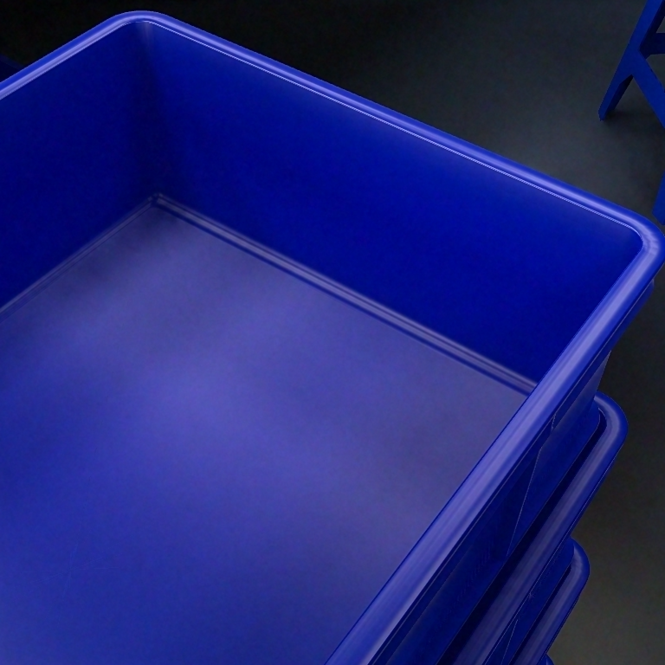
Looking through the camera, the point at x=583, y=663 is about one hundred thirty-five centimetres away.
In this photo, of the point at x=259, y=648 and the point at x=253, y=96, the more distant one is the point at x=253, y=96.
The point at x=122, y=144 lies at roughly seventy-five centimetres from the camera.
From the viewpoint of this photo, the point at x=384, y=530 is sixty-one centimetres away.
Measured from the camera, the closer of the point at x=126, y=581 and the point at x=80, y=319 is the point at x=126, y=581.
A straight line from the point at x=80, y=319 to the point at x=126, y=581 would be twenty centimetres long.
The distance from the point at x=583, y=663 to the point at x=259, y=648 is ninety-one centimetres.
